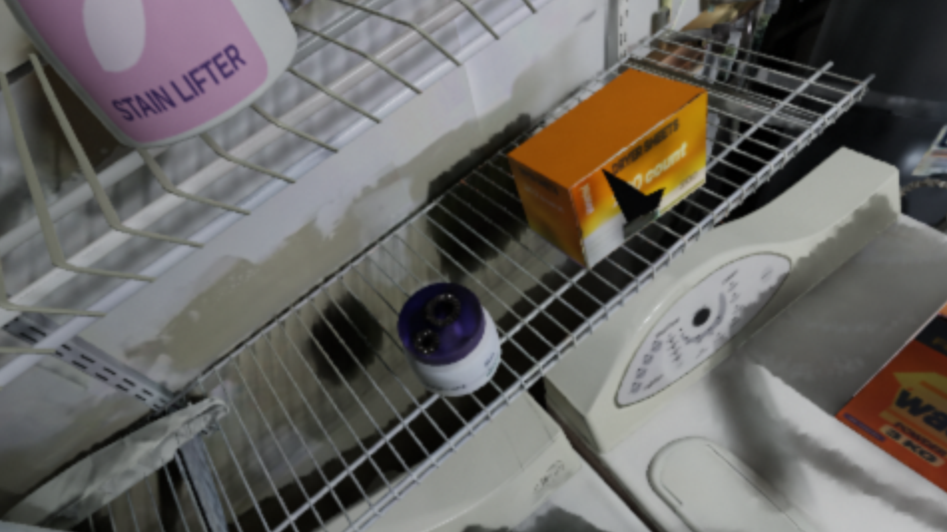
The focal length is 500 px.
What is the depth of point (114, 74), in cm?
19.5
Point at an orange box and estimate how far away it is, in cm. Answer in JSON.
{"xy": [642, 116], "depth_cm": 51.7}
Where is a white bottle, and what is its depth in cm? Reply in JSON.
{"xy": [174, 2], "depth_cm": 18.6}
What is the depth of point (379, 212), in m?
0.725
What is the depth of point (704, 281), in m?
0.726
